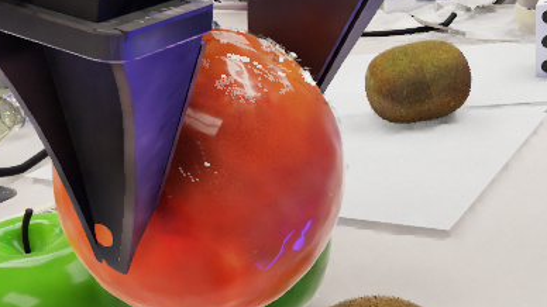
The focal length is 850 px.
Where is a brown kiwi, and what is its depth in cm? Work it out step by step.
Location: (413, 72)
Edges: (365, 92), (470, 71)
Size in the image = √((470 - 365)² + (92 - 71)²) = 107 px
Real size ≈ 7.1 cm
Depth = focal length · real size / size in the image = 850 · 7.1 / 107 = 56.4 cm
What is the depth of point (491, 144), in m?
0.533
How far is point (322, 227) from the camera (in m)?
0.203
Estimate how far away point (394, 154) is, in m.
0.538
